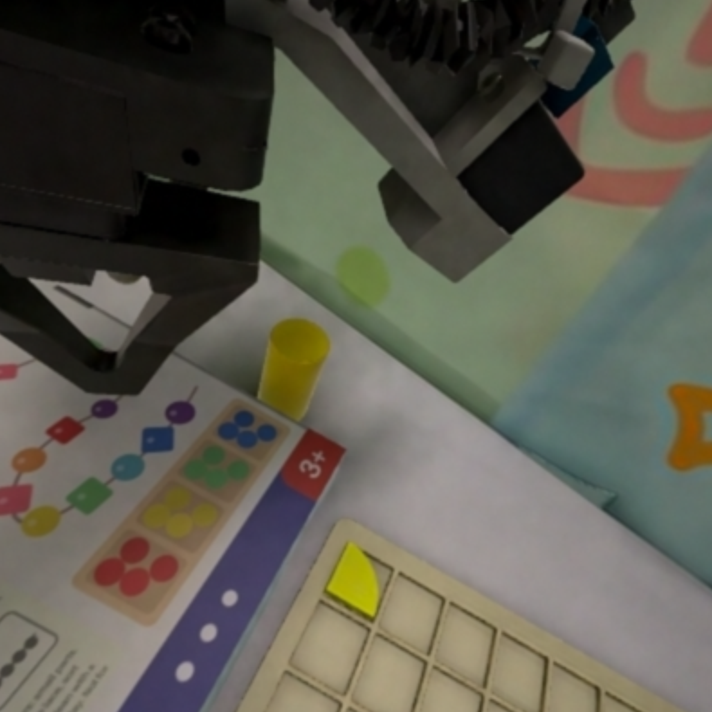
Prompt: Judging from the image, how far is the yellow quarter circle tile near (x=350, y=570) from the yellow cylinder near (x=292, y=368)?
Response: about 9.8 centimeters

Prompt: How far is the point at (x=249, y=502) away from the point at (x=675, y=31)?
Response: about 26.3 centimeters

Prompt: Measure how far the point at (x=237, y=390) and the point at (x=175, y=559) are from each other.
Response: about 7.9 centimeters

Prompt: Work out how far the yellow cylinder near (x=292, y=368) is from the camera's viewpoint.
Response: about 20.4 centimeters

